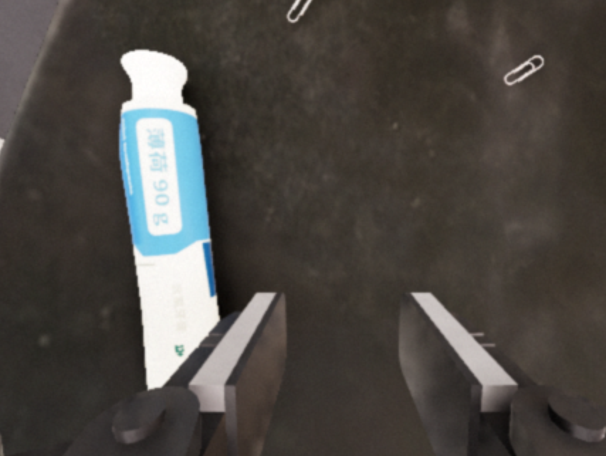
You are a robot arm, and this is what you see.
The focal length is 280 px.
Question: Tell me the distance from the viewpoint to the point at [521, 213]. Write numbers in words.
Answer: Fifteen centimetres.

Question: Straight-line distance, the point at [521, 213] to the point at [290, 228]? Write numbers in words.
Answer: Thirteen centimetres.

Question: Distance from the point at [466, 101] to the point at [420, 53]? Write numbers in words.
Answer: Four centimetres.

